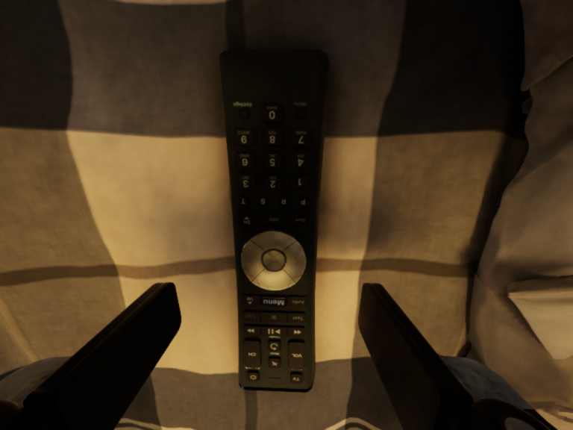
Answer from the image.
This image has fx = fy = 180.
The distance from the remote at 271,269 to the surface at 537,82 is 14.1cm.
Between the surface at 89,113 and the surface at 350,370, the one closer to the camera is the surface at 89,113.
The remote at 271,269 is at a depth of 9.7cm.
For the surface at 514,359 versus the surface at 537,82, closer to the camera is the surface at 537,82.
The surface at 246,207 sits 9.0cm from the camera.
